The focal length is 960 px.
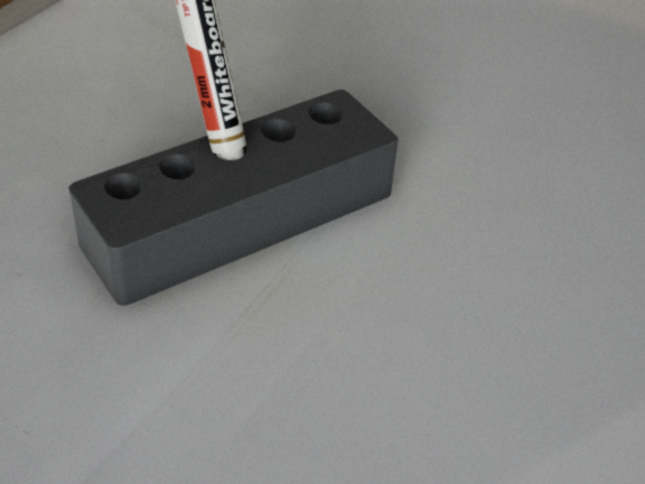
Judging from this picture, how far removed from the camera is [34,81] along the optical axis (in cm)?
52.1

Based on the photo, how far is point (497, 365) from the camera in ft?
1.296

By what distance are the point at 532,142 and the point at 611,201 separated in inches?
2.13

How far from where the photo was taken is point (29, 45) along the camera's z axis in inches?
21.50

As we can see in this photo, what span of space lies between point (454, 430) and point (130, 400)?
0.126 m

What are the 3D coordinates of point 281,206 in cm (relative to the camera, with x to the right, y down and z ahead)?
(-1.8, -1.6, 42.5)

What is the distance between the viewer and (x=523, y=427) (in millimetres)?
374

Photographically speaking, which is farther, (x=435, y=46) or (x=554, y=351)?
(x=435, y=46)

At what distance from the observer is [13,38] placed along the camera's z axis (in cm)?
55.0

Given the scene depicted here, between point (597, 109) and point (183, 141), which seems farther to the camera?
point (597, 109)

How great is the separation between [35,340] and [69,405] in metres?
0.038

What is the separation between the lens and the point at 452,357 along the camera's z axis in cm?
39.7

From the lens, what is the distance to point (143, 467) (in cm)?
35.2

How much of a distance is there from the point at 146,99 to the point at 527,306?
0.761ft

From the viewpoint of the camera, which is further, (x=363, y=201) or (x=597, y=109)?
(x=597, y=109)

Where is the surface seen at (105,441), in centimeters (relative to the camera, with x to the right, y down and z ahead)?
(-8.1, 7.5, 35.9)

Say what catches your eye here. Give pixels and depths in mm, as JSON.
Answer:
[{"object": "white whiteboard marker", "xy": [211, 91], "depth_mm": 417}, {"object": "dark grey marker holder", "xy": [148, 203], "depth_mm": 404}]

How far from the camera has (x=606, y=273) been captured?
436 mm
